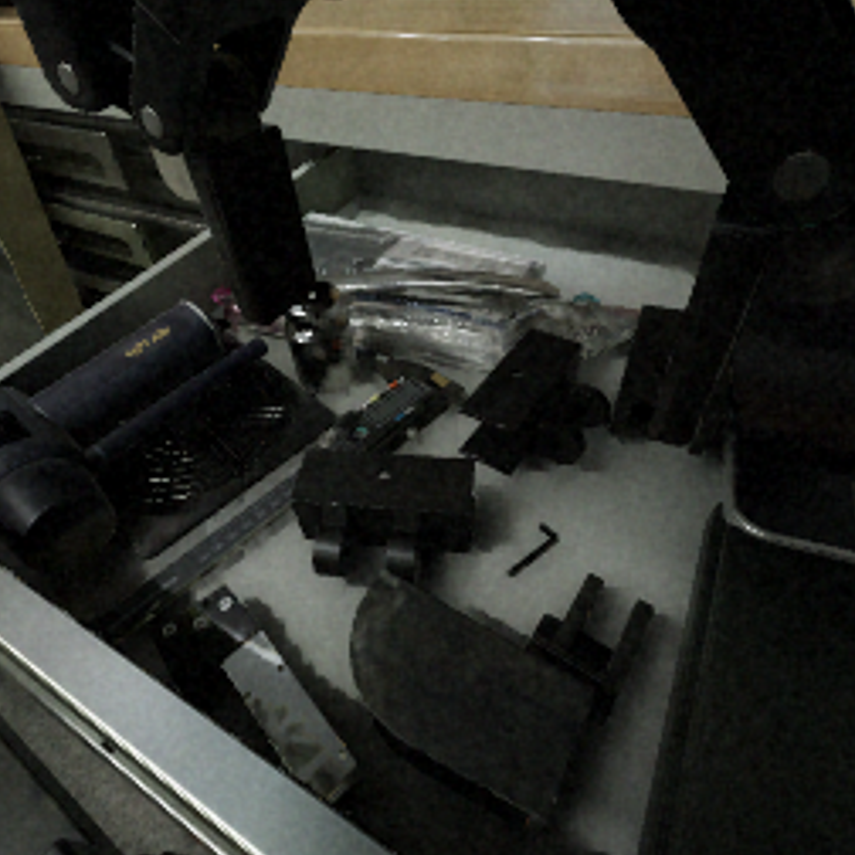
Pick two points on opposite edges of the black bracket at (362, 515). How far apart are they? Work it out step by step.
Actual size ≈ 8.0 cm
Edges: (291, 511), (471, 522)
Apparent size = √((471 - 291)² + (522 - 511)²) = 180 px
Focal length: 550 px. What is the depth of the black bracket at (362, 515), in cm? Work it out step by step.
Depth = focal length · actual size / apparent size = 550 · 8.0 / 180 = 24.4 cm
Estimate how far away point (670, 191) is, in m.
0.384
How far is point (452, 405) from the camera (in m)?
0.317
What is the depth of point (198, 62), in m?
0.085
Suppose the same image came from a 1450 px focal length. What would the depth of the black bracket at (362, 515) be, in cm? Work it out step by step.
Depth = focal length · actual size / apparent size = 1450 · 8.0 / 180 = 64.4 cm
